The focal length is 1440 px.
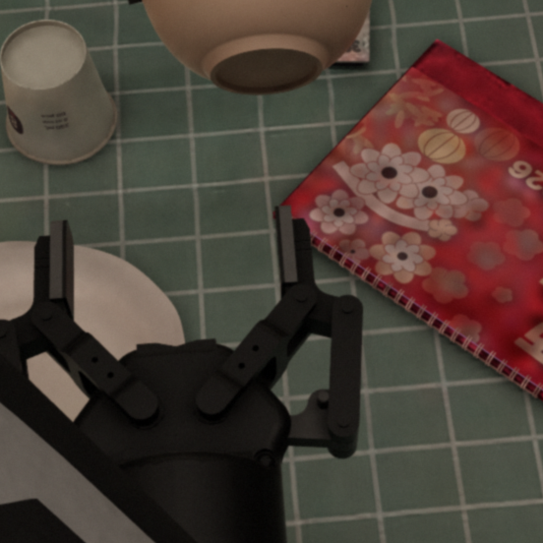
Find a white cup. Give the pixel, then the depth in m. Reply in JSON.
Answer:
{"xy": [49, 117], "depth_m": 0.908}

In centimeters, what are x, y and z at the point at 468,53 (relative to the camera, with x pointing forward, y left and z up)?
(98.1, -13.6, 15.0)

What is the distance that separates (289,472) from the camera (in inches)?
33.25

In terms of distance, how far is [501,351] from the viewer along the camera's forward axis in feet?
2.830

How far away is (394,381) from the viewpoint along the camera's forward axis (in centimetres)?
86.9

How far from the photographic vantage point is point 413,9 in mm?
1000

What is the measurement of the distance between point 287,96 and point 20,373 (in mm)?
661

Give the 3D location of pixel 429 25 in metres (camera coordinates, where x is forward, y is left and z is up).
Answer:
(0.993, -0.110, 0.172)

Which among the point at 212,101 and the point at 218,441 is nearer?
the point at 218,441

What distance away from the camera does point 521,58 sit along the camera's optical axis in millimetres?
977

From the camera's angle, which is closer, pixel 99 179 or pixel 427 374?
pixel 427 374

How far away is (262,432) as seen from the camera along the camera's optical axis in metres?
0.544

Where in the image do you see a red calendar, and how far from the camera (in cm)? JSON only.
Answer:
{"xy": [528, 206], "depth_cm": 90.9}

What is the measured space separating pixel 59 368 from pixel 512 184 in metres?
0.308

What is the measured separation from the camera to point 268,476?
1.730ft

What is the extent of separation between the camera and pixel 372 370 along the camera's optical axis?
2.864 ft

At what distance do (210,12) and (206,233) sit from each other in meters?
0.301

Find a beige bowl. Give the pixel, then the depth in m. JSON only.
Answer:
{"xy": [229, 24], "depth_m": 0.635}

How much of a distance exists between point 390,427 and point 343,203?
15.0cm

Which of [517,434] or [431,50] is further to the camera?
[431,50]
